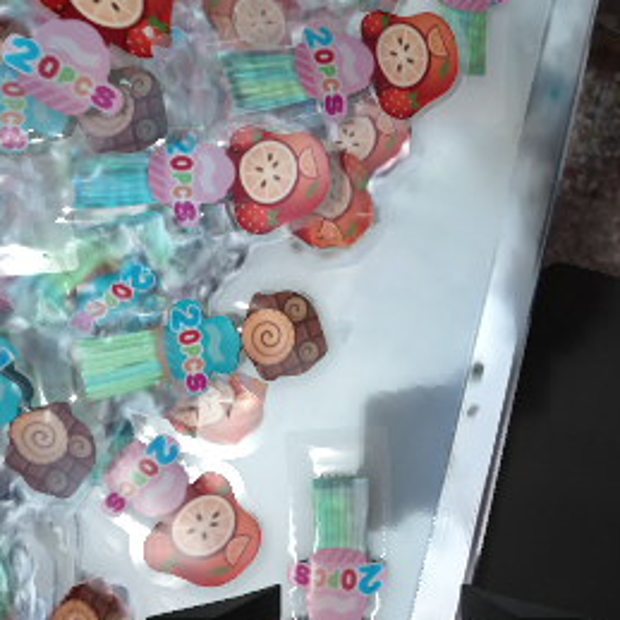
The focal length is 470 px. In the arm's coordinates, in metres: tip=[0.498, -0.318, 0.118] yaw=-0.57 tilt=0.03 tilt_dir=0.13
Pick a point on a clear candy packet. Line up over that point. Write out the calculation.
Clear candy packet: at (343, 582)
Where the gripper would land: (369, 531)
Gap right in the image ≈ -0.015 m
Gap up in the image ≈ -0.027 m
Image right, in the arm's axes = (cos(yaw), sin(yaw)) = (cos(-0.57), sin(-0.57)) = (0.842, -0.540)
Image up, in the arm's axes = (-sin(yaw), cos(yaw)) = (0.540, 0.842)
Move = gap right × image right + gap up × image up = -0.015 × (0.842, -0.540) + (-0.027) × (0.540, 0.842) = (-0.027, -0.015) m
New position = tip + move = (0.498, -0.318) + (-0.027, -0.015) = (0.471, -0.333) m
Length of the move = √((-0.027)² + (-0.015)²) = 0.031 m
Lined up before moving (within 0.02 m)? 0.031 ≥ 0.02, so no
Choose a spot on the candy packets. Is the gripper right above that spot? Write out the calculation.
Candy packets: at (34, 140)
Where the gripper would land: (369, 531)
Gap right in the image ≈ -0.164 m
Gap up in the image ≈ 0.200 m
Image right, in the arm's axes = (cos(yaw), sin(yaw)) = (cos(-0.57), sin(-0.57)) = (0.842, -0.540)
Image up, in the arm's axes = (-sin(yaw), cos(yaw)) = (0.540, 0.842)
Move = gap right × image right + gap up × image up = -0.164 × (0.842, -0.540) + 0.200 × (0.540, 0.842) = (-0.030, 0.257) m
New position = tip + move = (0.498, -0.318) + (-0.030, 0.257) = (0.468, -0.061) m
Length of the move = √((-0.030)² + 0.257²) = 0.259 m
Lined up (within 0.02 m)? 0.259 ≥ 0.02, so no
